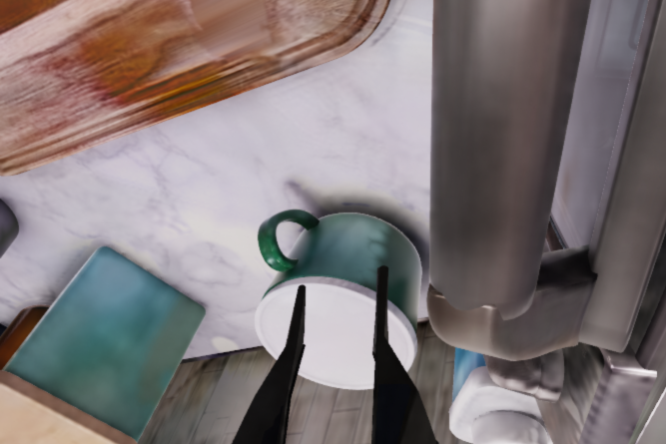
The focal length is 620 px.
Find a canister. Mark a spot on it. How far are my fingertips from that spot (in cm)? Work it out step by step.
Where the fingertips would meet: pixel (340, 307), depth ≈ 14.0 cm
Canister: pixel (91, 346), depth ≈ 48.4 cm
Forward = object depth - fingertip depth = 48.4 - 14.0 = 34.4 cm
Right of the fingertips ≈ -21.8 cm
Down from the fingertips ≈ 8.1 cm
Distance = √(forward² + right² + down²) = √(34.4² + (-21.8)² + 8.1²) = 41.5 cm
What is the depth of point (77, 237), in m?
0.54
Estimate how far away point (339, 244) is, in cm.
41.4
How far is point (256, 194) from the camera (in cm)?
46.2
